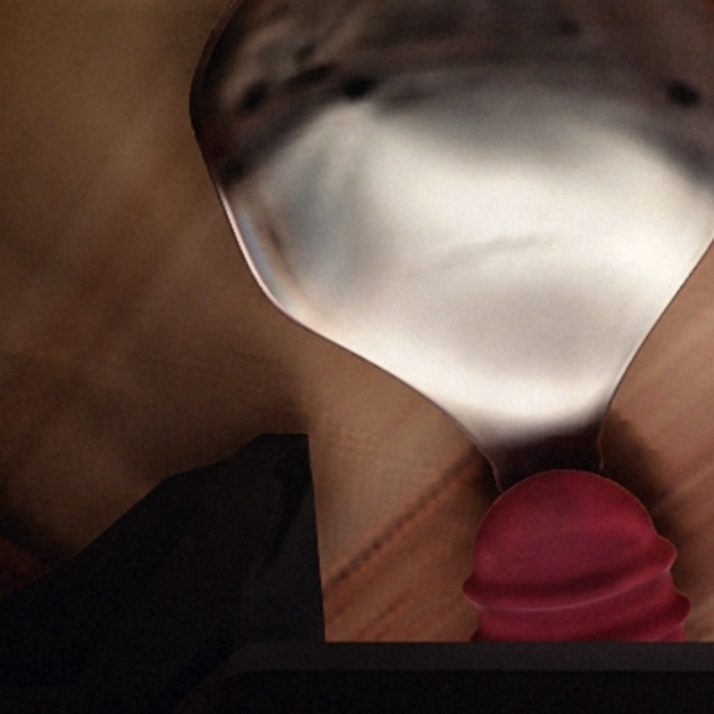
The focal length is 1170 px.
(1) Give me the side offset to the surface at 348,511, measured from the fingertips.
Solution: Something like 2.1 cm to the left.
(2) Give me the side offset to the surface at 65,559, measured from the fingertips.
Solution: Something like 4.8 cm to the left.
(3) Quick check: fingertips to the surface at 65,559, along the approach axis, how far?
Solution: Approx. 0.7 cm.
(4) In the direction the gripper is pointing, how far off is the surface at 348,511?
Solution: It's 0.5 cm.
